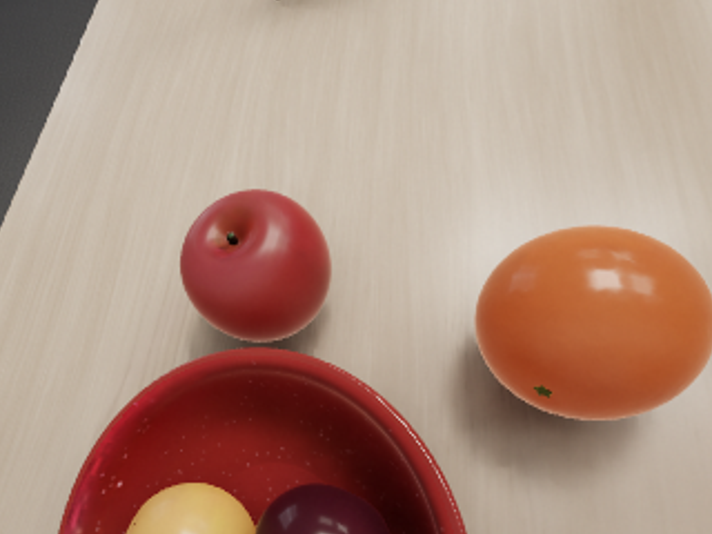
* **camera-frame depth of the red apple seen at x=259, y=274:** 193 mm
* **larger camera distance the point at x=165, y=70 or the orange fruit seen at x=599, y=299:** The point at x=165, y=70
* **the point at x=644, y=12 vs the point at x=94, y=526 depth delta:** 149 mm
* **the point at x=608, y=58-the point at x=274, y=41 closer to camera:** The point at x=608, y=58
